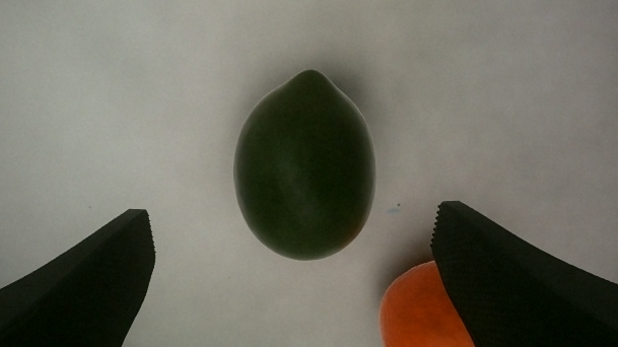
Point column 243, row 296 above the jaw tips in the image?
No.
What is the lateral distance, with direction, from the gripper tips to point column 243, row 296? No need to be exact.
1 inch left.
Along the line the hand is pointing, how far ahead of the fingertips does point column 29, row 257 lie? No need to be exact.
3 inches.
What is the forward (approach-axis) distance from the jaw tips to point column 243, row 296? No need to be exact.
3 inches.
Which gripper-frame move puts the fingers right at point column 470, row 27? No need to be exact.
3 inches right / 2 inches up / 3 inches forward.
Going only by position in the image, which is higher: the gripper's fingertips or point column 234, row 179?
Point column 234, row 179 is higher in the image.
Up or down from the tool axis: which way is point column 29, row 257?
It's down in the gripper's frame.
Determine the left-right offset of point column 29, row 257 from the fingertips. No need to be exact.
6 inches left.
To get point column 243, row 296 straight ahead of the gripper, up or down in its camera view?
Down.
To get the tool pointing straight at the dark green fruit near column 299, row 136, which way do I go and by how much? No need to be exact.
0 inches right / 1 inch up.
